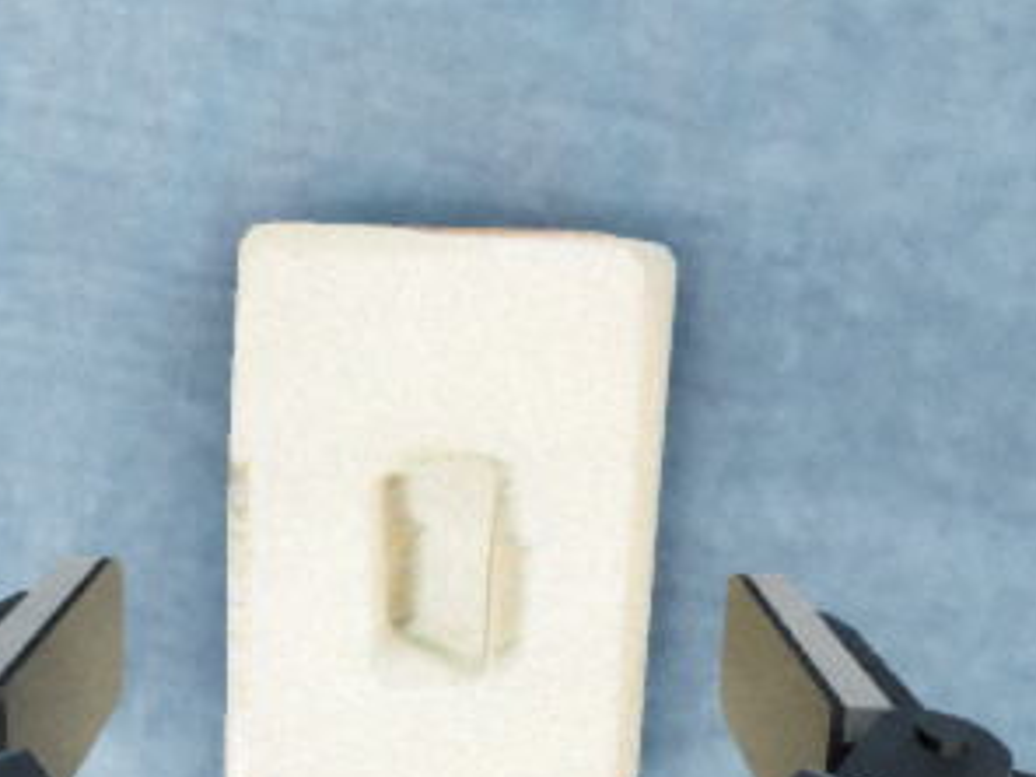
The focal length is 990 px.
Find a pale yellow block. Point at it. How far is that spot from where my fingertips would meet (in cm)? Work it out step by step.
Where the fingertips would meet: at (424, 611), depth: about 14.6 cm
Pale yellow block: at (477, 491), depth: about 17.5 cm
Forward = object depth - fingertip depth = 17.5 - 14.6 = 2.9 cm
Right of the fingertips: about 0.9 cm
Down from the fingertips: about -1.2 cm
Distance = sqrt(forward^2 + right^2 + down^2) = sqrt(2.9^2 + 0.9^2 + (-1.2)^2) = 3.3 cm
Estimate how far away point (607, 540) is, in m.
0.161
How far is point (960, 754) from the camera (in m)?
0.093
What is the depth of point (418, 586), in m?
0.177
